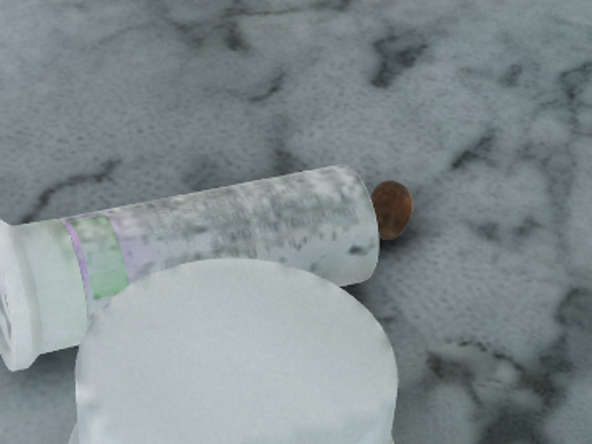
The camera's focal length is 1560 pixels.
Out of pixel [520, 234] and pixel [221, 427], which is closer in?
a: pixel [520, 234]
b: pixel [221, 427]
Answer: b
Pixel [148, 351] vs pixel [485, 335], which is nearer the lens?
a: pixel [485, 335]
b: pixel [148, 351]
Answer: b
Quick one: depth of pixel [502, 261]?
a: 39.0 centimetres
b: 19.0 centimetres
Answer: a
